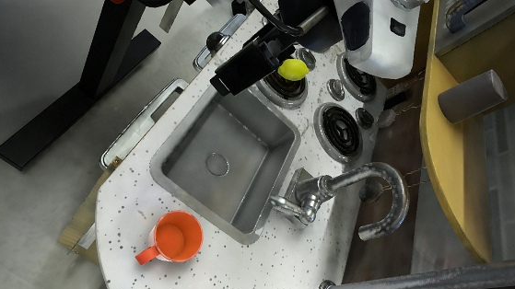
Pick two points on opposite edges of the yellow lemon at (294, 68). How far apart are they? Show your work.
Real size ~ 4.1 cm
Edge pixels: (285, 78), (302, 61)
Size in pixels = sqrt((302 - 285)**2 + (78 - 61)**2) = 24 px
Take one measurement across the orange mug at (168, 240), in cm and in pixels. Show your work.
Real size ~ 5.5 cm
Edge pixels: (152, 230), (193, 257)
Size in pixels = sqrt((193 - 152)**2 + (257 - 230)**2) = 49 px
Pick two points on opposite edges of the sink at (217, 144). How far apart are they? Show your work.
Real size ~ 18.5 cm
Edge pixels: (183, 119), (280, 189)
Size in pixels = sqrt((280 - 183)**2 + (189 - 119)**2) = 120 px
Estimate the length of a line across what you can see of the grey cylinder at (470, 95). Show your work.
Real size ~ 4.2 cm
Edge pixels: (464, 81), (479, 113)
Size in pixels = sqrt((479 - 464)**2 + (113 - 81)**2) = 35 px
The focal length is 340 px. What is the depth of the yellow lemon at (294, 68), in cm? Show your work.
Depth = focal length * real size / size in pixels = 340 * 4.1 / 24 = 58.1 cm
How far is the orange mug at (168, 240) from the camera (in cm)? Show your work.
Depth = focal length * real size / size in pixels = 340 * 5.5 / 49 = 38.2 cm
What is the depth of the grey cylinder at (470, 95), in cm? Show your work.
Depth = focal length * real size / size in pixels = 340 * 4.2 / 35 = 40.8 cm
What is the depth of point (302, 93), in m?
0.661
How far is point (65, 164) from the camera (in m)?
0.890
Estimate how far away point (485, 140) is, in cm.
48.8
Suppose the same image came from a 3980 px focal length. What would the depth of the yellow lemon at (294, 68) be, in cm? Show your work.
Depth = focal length * real size / size in pixels = 3980 * 4.1 / 24 = 679.9 cm
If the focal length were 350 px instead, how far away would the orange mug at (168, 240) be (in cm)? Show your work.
Depth = focal length * real size / size in pixels = 350 * 5.5 / 49 = 39.3 cm
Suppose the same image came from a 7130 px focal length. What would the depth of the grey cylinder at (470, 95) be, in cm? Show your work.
Depth = focal length * real size / size in pixels = 7130 * 4.2 / 35 = 855.6 cm
